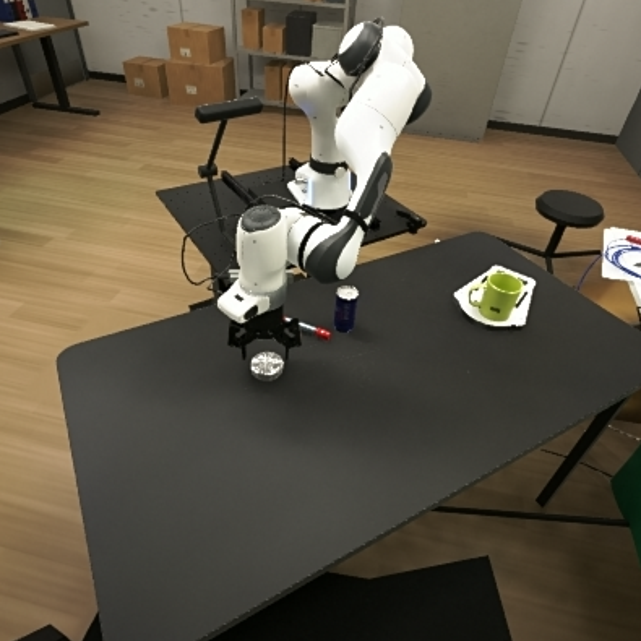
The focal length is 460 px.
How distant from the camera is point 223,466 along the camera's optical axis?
840mm

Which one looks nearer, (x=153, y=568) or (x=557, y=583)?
(x=153, y=568)

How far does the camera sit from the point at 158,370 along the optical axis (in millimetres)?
1001

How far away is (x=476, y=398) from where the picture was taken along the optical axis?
993 millimetres

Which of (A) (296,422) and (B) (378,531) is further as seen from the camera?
(A) (296,422)

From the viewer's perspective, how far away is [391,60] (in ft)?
2.849

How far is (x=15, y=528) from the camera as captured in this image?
55.72 inches

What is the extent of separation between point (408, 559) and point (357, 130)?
1240 millimetres

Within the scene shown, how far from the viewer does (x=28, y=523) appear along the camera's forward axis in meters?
1.428

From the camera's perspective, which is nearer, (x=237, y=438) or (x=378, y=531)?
(x=378, y=531)

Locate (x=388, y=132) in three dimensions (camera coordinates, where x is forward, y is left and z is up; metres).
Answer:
(0.823, -0.122, 0.341)

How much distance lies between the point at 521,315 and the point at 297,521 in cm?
77.7

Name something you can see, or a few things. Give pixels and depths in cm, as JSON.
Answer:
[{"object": "yellow-green mug", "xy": [507, 297], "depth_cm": 110.3}, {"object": "dark blue can", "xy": [343, 320], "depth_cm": 110.1}]

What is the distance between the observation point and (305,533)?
0.757 metres

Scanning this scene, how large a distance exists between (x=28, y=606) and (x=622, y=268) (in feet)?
6.533

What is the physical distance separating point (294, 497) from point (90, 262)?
7.037 ft

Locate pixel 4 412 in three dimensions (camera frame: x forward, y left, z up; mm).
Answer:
(1723, 1187, -344)

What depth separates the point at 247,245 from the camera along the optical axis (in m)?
0.762
